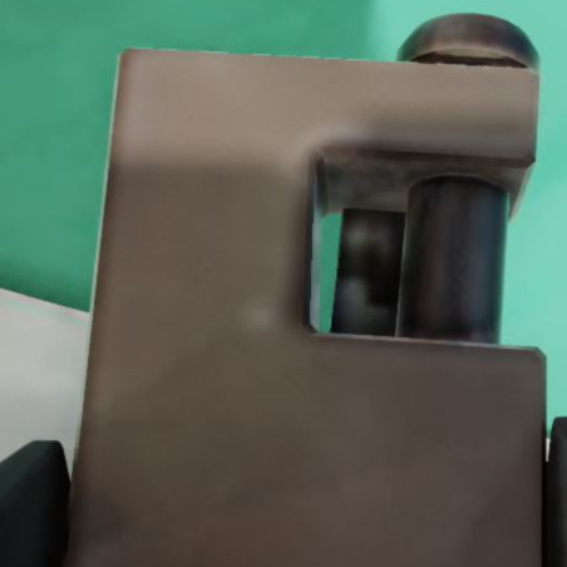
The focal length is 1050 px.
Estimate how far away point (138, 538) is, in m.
0.099
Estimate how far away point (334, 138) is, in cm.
11.1
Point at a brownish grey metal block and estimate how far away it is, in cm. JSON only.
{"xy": [363, 474], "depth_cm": 10.1}
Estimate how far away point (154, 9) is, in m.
0.199
